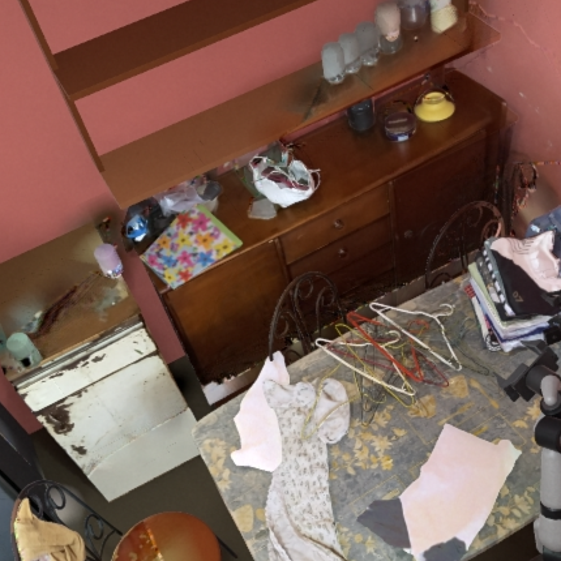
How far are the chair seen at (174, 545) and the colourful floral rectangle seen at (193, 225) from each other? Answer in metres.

They're about 1.15 meters apart.

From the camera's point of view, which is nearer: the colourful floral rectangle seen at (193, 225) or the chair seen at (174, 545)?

The chair is in front.

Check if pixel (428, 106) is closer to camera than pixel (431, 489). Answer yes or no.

no

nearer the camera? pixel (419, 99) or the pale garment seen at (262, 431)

The pale garment seen at (262, 431) is the nearer one.

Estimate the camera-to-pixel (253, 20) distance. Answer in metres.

It's 2.37 meters away.

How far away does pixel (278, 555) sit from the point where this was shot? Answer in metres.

1.96 meters, roughly.

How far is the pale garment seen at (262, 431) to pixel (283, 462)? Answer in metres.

They're about 0.13 meters apart.

